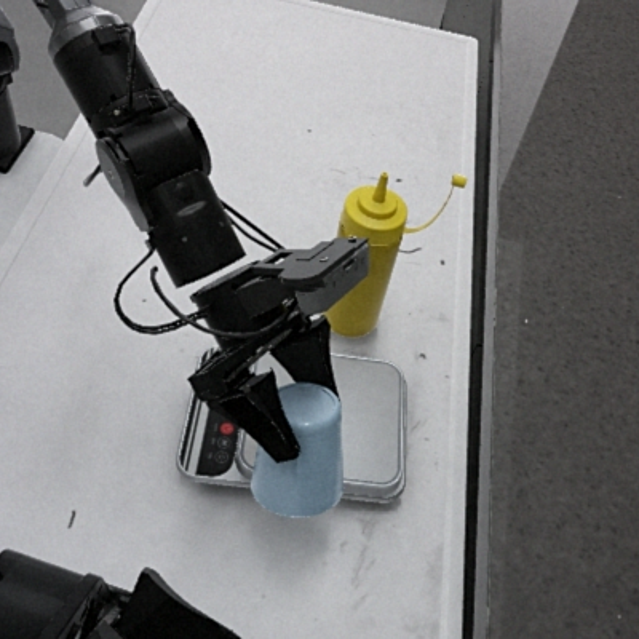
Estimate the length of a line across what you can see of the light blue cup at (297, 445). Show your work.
True size ≈ 10.2 cm
Endpoints: (297, 383), (297, 517)
Size in pixels = 517 - 383 = 134 px
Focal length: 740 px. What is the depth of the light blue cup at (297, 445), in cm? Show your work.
Distance = focal length × true size / size in pixels = 740 × 10.2 / 134 = 56.3 cm
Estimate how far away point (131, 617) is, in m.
0.443
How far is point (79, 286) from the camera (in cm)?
76.8
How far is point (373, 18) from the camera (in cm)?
118.8
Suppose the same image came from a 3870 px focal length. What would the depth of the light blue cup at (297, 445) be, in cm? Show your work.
Distance = focal length × true size / size in pixels = 3870 × 10.2 / 134 = 294.6 cm
